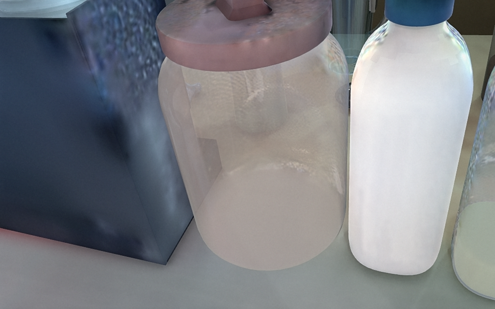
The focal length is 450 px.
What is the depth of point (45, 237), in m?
0.467
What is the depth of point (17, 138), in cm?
37.0
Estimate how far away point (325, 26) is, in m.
0.294
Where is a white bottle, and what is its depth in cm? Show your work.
Position in the image: (432, 93)
Edges: (350, 146), (461, 148)
Size in pixels = √((461 - 350)² + (148 - 146)²) = 111 px
Actual size ≈ 7.2 cm
Distance = focal length · actual size / size in pixels = 450 · 7.2 / 111 = 29.2 cm
